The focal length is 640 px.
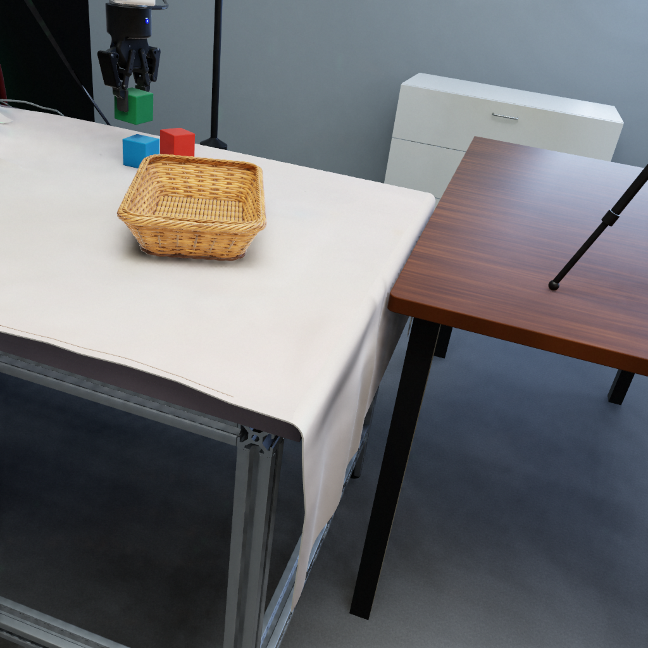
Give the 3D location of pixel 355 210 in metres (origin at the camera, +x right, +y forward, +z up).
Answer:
(0.057, 1.137, 0.202)

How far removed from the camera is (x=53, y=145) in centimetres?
125.9

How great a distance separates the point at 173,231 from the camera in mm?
830

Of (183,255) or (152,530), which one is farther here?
(152,530)

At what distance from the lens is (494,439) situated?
1836 mm

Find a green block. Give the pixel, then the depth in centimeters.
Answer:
(141, 107), 114.9 centimeters

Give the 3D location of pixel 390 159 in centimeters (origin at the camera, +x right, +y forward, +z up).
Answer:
(29.6, 284.1, 72.9)

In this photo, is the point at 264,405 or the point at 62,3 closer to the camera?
the point at 264,405

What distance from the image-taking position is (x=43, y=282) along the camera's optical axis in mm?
771

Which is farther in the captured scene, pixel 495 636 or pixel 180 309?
pixel 495 636

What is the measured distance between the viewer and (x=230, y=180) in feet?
3.543

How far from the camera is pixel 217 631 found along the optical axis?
1.218 m

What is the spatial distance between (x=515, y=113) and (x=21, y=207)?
2163 mm

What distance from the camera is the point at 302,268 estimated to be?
0.896 metres

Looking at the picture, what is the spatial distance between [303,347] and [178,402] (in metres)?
0.149

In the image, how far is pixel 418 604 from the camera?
52.10 inches

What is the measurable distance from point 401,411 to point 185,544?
2.119 feet

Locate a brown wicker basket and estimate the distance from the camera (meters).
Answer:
(182, 214), 0.995 meters

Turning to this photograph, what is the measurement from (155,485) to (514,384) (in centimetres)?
119.5
